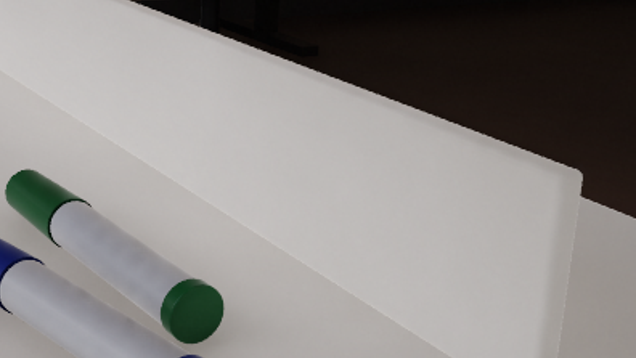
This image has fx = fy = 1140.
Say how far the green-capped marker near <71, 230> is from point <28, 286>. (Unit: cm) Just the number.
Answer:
5.4
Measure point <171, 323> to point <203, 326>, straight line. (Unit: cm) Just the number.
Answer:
1.1
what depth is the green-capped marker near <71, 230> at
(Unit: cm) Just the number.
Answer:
38.6
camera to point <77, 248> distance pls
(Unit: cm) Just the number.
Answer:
38.1
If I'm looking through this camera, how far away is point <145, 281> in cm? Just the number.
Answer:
34.7
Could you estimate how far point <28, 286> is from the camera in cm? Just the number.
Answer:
33.5
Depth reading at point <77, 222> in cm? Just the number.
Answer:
38.7
